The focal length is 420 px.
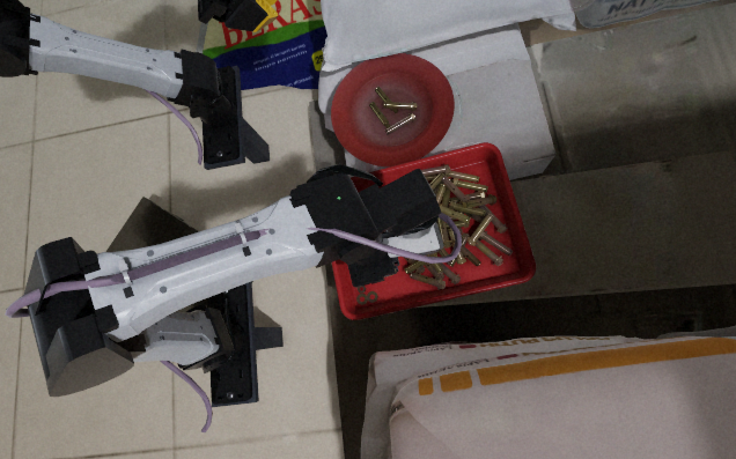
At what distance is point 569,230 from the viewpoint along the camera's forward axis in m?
0.689

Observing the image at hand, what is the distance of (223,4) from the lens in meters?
0.526

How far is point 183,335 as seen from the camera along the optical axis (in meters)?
0.502

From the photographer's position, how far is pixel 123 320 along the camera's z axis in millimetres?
311

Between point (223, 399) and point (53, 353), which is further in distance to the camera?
point (223, 399)

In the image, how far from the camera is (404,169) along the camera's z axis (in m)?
0.722

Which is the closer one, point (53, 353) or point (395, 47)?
point (53, 353)

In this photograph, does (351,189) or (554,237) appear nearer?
(351,189)

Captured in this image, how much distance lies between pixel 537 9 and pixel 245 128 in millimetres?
600

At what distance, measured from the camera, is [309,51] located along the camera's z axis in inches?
41.43

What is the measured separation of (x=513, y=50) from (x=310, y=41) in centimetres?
50.1

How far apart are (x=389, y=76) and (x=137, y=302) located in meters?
0.611

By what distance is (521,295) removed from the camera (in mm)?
680

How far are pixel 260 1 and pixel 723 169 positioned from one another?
2.432ft

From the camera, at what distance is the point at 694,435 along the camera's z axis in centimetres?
35.5

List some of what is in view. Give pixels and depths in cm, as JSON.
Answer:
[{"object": "red bowl", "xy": [421, 84], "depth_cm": 76.5}]

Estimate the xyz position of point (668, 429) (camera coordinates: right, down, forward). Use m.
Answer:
(0.255, 0.170, 0.359)

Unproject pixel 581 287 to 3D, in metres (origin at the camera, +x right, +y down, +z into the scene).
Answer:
(0.337, 0.091, 0.668)
